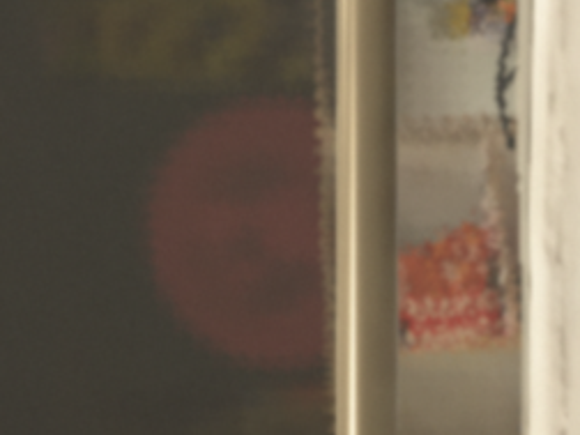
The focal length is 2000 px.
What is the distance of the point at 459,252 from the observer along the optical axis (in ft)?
2.766

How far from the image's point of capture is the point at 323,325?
87.1cm

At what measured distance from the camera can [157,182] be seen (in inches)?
32.27

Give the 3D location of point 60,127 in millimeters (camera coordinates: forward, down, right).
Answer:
(802, -35, -90)

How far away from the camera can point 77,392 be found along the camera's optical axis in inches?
35.31

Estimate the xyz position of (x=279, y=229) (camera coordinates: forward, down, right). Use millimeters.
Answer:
(835, 5, -4)

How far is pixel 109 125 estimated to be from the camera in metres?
0.801

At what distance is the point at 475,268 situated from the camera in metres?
0.849

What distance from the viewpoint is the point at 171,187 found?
32.33 inches

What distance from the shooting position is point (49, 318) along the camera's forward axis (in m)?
0.868

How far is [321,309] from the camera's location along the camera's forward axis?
2.837ft

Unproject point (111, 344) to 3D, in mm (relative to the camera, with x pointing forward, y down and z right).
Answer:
(878, 55, -77)
